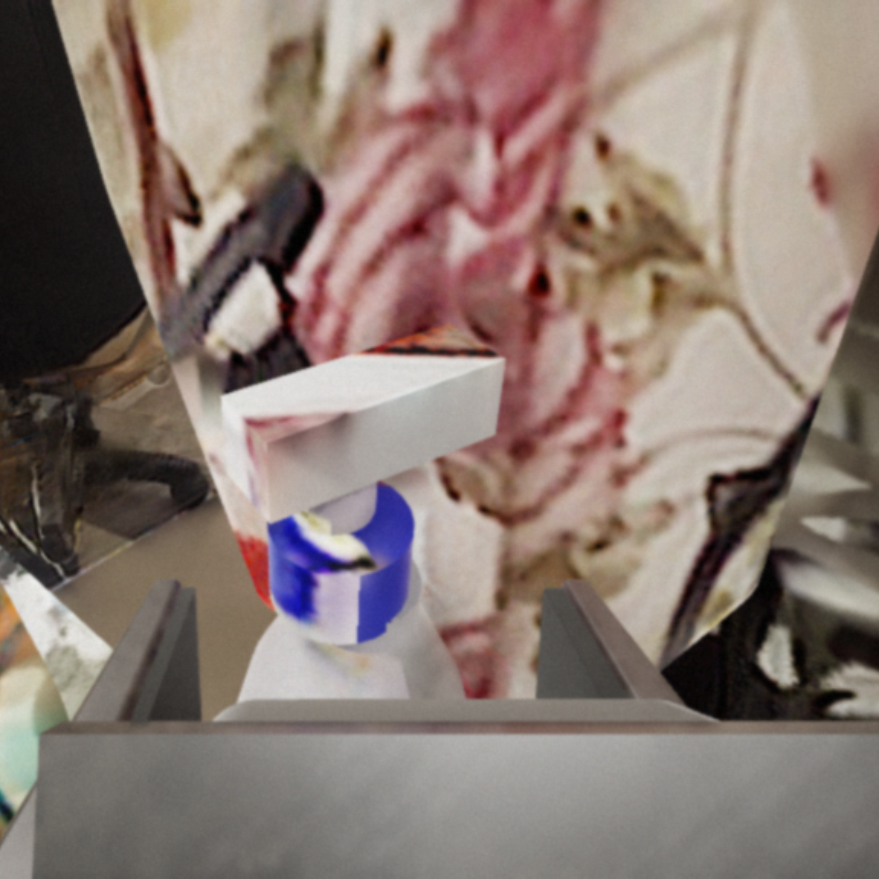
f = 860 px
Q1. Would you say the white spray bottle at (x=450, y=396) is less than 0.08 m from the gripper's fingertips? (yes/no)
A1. yes

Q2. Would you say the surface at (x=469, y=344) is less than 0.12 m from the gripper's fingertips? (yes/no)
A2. yes

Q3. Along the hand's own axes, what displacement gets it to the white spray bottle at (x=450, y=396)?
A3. 0.015 m to the right, 0.038 m up, 0.029 m forward

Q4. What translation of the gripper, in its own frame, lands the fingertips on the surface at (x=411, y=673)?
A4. 0.010 m to the right, 0.022 m down, 0.035 m forward

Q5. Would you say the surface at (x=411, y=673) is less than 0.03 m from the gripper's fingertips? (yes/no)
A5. no

